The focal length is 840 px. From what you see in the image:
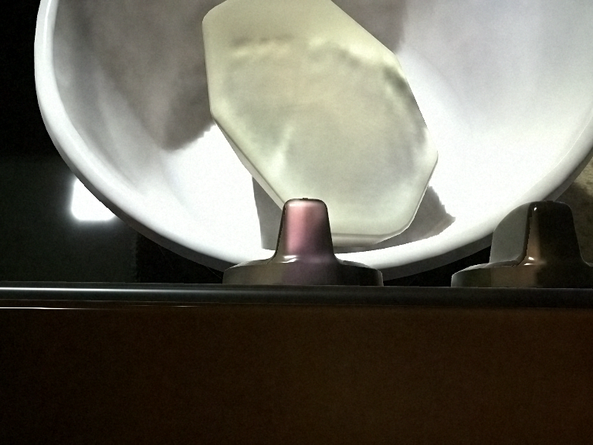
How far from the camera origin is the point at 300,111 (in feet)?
1.394

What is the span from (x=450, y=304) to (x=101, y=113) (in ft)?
0.939

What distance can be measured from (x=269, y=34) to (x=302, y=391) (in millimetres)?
300

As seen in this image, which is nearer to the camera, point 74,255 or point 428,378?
point 428,378

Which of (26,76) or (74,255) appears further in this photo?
(26,76)

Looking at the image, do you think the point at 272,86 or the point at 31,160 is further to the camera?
the point at 31,160

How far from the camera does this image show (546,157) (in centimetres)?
39.0

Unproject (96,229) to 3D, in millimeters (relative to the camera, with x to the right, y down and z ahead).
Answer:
(-120, 4, 507)

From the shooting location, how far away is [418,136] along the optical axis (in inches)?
16.60

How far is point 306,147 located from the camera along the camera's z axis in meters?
0.418

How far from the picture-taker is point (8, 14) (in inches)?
22.59

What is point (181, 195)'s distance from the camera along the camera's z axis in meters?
0.486

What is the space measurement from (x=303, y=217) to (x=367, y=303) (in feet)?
0.189

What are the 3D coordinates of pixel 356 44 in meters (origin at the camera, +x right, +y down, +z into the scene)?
(0.032, -0.094, 0.446)

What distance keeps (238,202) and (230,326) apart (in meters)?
0.317

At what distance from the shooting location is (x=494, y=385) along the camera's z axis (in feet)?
0.592

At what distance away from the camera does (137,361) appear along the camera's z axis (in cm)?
18.1
